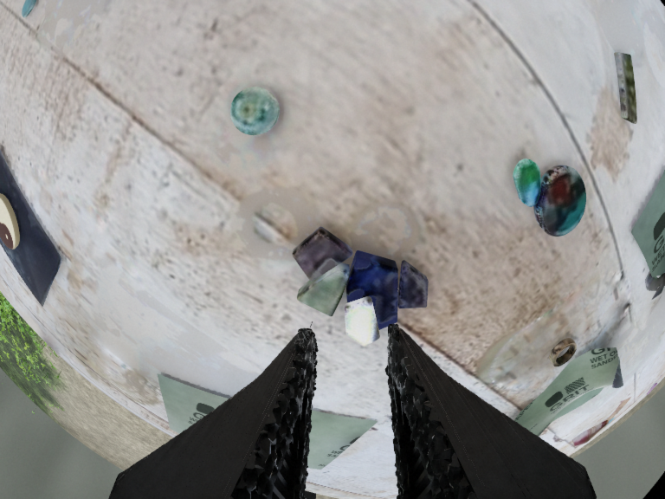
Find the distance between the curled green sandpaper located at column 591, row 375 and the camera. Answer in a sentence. By my estimate, the curled green sandpaper located at column 591, row 375 is 0.132 m from the camera.
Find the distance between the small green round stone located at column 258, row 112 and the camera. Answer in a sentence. By my estimate, the small green round stone located at column 258, row 112 is 0.082 m from the camera.
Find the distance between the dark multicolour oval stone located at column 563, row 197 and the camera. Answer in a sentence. By my estimate, the dark multicolour oval stone located at column 563, row 197 is 0.086 m from the camera.
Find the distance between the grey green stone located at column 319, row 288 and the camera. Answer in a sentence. By my estimate, the grey green stone located at column 319, row 288 is 0.105 m from the camera.
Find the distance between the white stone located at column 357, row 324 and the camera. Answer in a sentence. By my estimate, the white stone located at column 357, row 324 is 0.106 m from the camera.
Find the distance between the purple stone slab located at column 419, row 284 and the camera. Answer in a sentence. By my estimate, the purple stone slab located at column 419, row 284 is 0.105 m from the camera.
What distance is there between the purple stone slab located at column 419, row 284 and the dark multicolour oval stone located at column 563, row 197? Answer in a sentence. The purple stone slab located at column 419, row 284 and the dark multicolour oval stone located at column 563, row 197 are 0.070 m apart.
